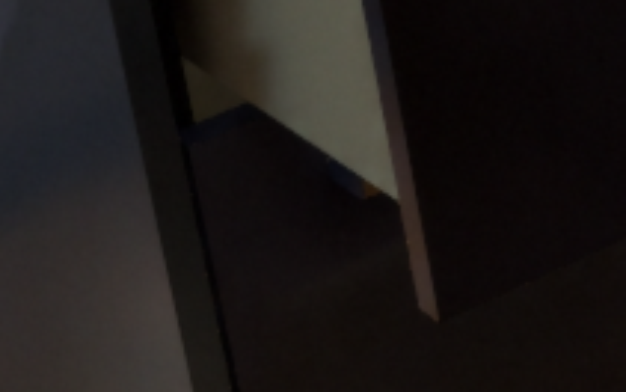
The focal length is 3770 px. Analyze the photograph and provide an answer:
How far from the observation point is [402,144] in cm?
157.4

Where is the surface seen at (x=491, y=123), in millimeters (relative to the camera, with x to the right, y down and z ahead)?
(75, -31, 1588)

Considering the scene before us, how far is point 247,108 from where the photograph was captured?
1.819 metres

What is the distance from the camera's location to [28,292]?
2.015 meters

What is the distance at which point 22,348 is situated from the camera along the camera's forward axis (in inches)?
81.20

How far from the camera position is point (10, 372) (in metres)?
2.098

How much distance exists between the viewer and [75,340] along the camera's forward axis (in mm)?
1975

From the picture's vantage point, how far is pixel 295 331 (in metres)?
1.864

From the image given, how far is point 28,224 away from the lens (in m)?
1.972

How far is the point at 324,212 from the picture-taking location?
1.848 meters
